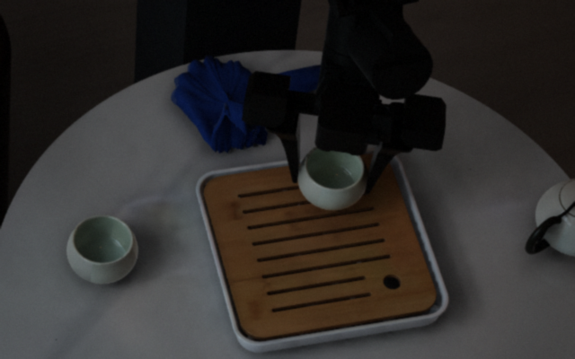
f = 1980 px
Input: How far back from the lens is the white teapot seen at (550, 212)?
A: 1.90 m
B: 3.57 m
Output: A
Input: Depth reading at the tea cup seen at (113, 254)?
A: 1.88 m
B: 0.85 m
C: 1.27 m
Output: A
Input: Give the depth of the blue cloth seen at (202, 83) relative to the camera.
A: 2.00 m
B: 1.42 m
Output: A
